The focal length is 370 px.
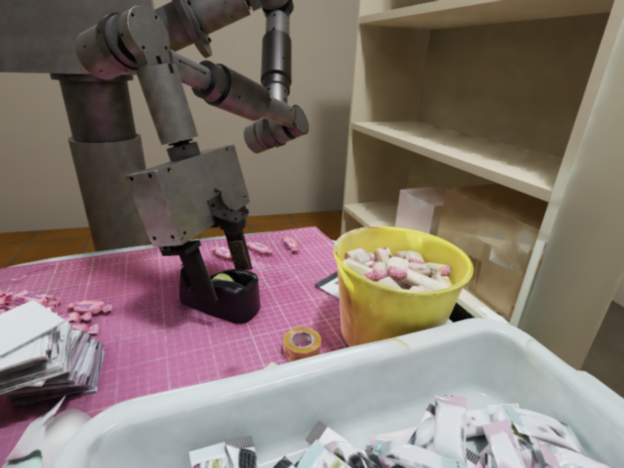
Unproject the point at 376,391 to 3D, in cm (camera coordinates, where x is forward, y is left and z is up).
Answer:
(34.6, -6.1, -14.8)

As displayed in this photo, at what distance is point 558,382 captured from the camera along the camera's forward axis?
1.071ft

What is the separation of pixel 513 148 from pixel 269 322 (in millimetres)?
989

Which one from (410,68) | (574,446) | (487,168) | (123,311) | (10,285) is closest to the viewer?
(574,446)

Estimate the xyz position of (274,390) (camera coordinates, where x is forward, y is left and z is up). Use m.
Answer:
(0.306, 0.031, -0.130)

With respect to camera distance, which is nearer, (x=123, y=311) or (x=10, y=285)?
(x=123, y=311)

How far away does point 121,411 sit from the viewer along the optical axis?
0.908ft

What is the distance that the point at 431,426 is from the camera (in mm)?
316

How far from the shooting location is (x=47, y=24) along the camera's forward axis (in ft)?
2.325

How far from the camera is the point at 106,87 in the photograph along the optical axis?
80.3 cm

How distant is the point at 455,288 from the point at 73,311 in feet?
1.586

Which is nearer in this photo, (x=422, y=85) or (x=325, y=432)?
(x=325, y=432)

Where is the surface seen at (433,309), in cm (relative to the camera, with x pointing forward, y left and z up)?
(37.7, -12.4, -7.8)

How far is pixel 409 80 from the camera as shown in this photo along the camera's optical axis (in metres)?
1.501

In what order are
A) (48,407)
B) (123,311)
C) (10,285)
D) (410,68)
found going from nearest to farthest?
(48,407) → (123,311) → (10,285) → (410,68)

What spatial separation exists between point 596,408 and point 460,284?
0.141 metres

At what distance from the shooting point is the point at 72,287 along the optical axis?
54.7 centimetres

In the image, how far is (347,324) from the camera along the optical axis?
434 millimetres

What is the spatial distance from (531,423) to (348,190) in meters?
1.364

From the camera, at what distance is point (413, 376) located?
357 millimetres

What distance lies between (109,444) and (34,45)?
79.0cm

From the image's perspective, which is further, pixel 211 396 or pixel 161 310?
pixel 161 310

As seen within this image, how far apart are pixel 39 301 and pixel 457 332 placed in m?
0.495
